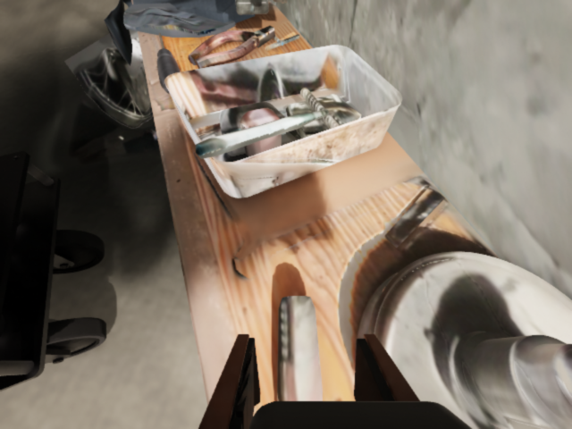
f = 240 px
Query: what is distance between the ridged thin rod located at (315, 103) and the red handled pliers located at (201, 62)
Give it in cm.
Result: About 18.8 centimetres.
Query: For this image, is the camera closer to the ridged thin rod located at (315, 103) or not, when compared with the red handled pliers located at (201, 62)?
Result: Yep.
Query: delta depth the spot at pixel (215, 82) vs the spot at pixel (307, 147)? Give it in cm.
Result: About 5.5 centimetres.
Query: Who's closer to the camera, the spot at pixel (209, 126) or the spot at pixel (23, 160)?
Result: The spot at pixel (209, 126).
